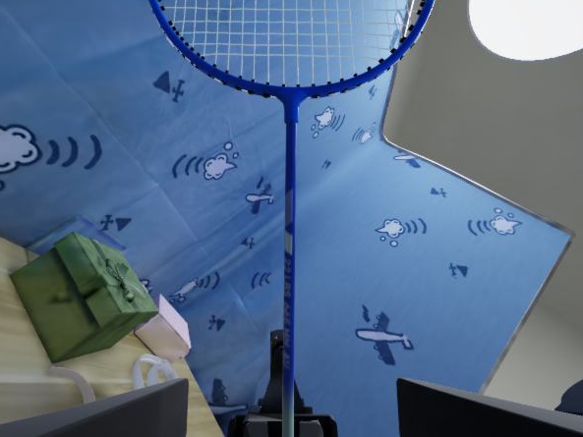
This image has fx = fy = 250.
> ok so the spot at pixel (217,127) and the spot at pixel (567,64), which one is further away from the camera in this shot
The spot at pixel (567,64).
> What distance separates the green gift box lid near (90,265) from the camera?
0.37 m.
> Camera distance of the long white strip near (153,376)?
0.50 m.
> Now find how far the long white strip near (153,376) is from the green gift box lid near (90,265).
0.27 m.
> Is it the case that the blue badminton racket near (294,96) lies farther from the camera than the spot at pixel (328,212)? Return a boolean.
False
> Checking: how far is the spot at pixel (87,75) from my camera right now?
0.34 m.
> Could you figure out which of the spot at pixel (330,184) and the spot at pixel (266,76) is farther away?
The spot at pixel (330,184).
